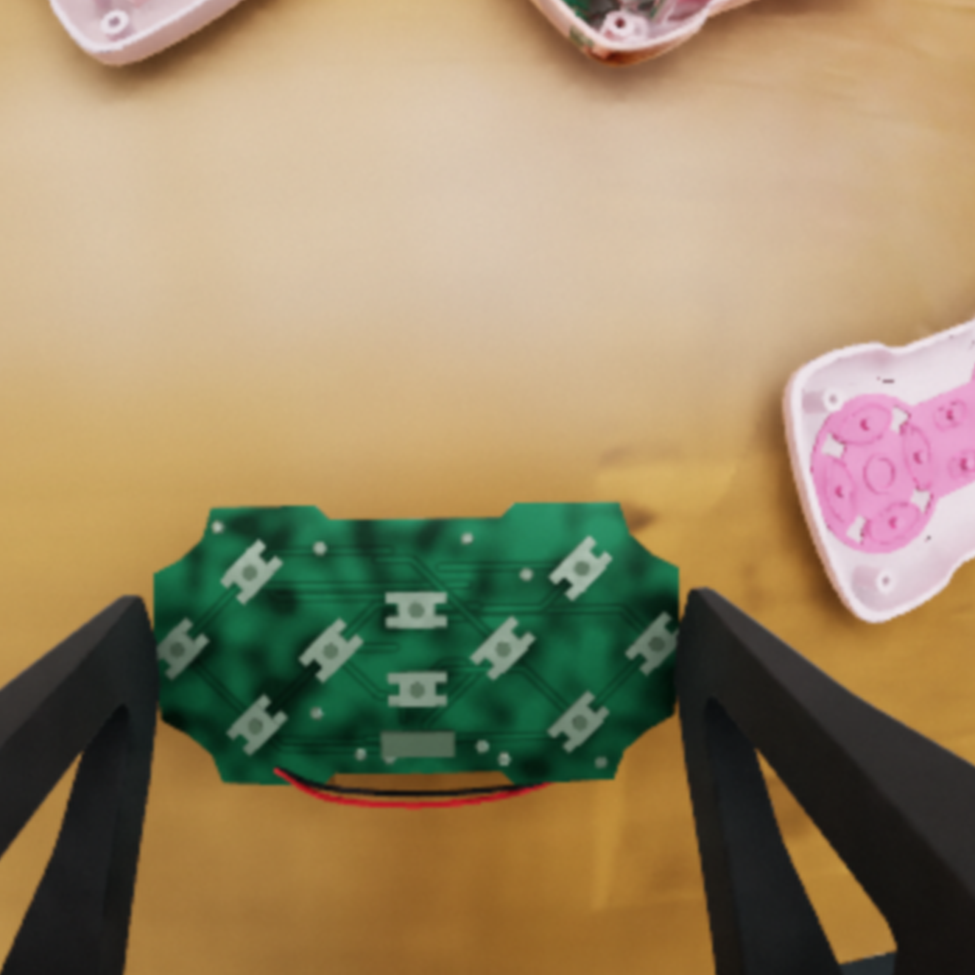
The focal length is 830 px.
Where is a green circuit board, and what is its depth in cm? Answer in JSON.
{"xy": [361, 643], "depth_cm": 11.3}
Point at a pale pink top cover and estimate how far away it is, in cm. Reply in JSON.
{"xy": [956, 442], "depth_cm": 15.0}
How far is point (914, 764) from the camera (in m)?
0.061
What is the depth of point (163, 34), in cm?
13.8
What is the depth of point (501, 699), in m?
0.112
